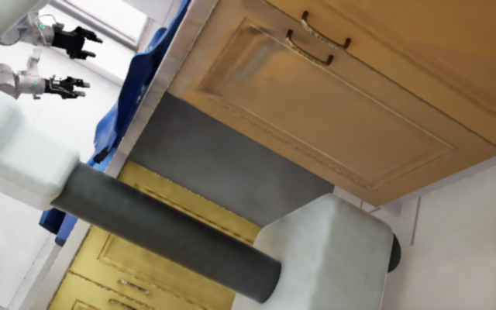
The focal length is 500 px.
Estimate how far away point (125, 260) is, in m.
1.52
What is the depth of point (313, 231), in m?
1.27
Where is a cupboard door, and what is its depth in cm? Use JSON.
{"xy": [349, 114], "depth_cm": 111.3}
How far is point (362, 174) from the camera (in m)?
1.30
